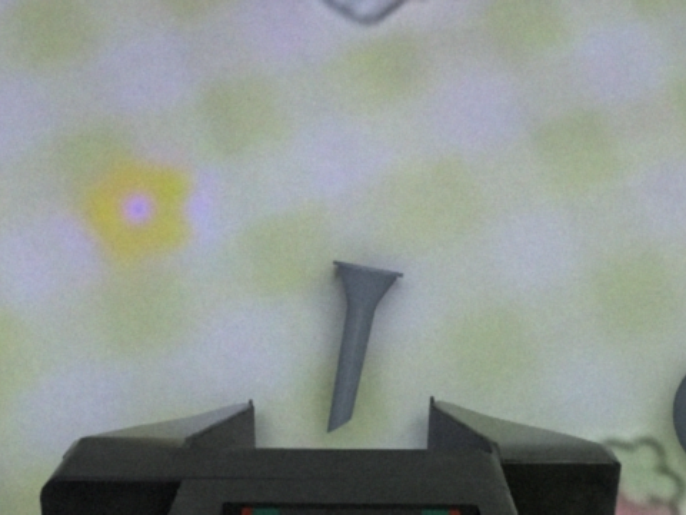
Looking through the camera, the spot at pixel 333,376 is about 0.229 m away.
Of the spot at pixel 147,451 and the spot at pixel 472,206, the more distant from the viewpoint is the spot at pixel 472,206.
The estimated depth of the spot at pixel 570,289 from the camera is 0.234 m.
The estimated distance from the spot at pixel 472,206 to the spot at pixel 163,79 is 0.102 m.
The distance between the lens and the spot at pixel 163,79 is 0.243 m.
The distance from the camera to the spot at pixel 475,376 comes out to 0.229 m.
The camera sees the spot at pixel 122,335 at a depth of 0.230 m.
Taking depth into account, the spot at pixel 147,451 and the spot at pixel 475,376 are 0.129 m apart.
